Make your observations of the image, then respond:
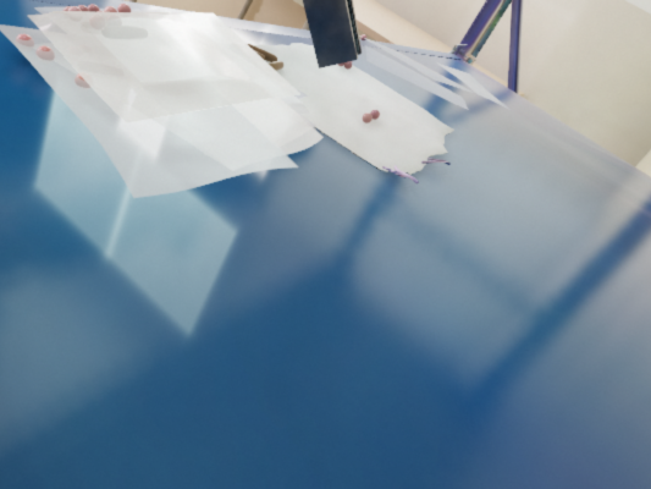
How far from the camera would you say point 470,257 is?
9.59 inches

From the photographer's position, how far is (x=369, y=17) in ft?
4.611

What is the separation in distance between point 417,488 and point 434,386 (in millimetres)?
38

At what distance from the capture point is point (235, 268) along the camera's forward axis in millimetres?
157

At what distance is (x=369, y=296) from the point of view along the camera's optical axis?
0.586ft

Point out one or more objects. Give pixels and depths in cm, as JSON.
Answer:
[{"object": "translucent bag", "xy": [183, 48], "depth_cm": 21.6}, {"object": "empty clear bag", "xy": [379, 59], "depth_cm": 50.7}]

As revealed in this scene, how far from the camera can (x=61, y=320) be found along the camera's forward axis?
11.4 cm

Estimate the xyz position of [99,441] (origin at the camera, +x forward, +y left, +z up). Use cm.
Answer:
(9.7, 4.3, -3.7)

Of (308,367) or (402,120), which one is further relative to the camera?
(402,120)

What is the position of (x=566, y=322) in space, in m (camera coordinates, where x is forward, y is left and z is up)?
(0.236, -0.108, -0.035)

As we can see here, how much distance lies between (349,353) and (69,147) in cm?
11.1

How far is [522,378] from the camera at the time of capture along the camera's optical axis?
0.598 feet

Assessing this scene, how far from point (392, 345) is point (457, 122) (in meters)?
0.340

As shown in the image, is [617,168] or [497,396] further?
[617,168]

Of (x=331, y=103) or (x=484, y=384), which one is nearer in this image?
(x=484, y=384)

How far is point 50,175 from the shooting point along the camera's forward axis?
15.1cm

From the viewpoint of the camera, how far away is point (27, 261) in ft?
0.402

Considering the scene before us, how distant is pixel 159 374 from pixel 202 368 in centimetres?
1.0
